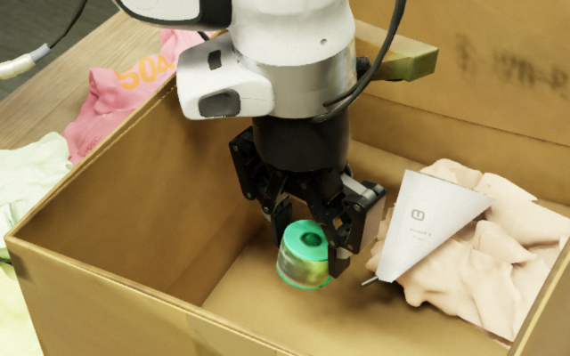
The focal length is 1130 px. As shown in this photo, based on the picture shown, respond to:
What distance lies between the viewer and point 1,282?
42.32 inches

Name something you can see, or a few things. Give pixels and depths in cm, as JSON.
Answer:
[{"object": "white cone", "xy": [436, 217], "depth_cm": 98.9}]

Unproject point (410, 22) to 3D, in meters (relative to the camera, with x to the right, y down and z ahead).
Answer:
(0.120, -0.149, 1.085)

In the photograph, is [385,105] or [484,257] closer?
[484,257]

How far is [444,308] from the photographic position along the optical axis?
101.5 cm

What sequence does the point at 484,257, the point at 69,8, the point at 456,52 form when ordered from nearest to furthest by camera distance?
the point at 484,257 < the point at 456,52 < the point at 69,8

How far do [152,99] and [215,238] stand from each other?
201mm

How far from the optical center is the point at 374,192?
2.815 ft

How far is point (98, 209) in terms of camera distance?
34.04 inches

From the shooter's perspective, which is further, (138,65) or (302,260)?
(138,65)

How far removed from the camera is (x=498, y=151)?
1123 mm

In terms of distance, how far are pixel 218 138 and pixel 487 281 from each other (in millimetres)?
266

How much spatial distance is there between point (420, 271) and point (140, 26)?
1.965 feet

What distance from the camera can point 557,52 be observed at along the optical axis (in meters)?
1.02

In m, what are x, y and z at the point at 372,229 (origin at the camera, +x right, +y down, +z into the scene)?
(0.068, 0.040, 0.882)

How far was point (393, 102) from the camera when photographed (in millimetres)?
1160

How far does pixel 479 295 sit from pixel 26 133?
22.74 inches

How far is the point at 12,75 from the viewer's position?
0.90 metres
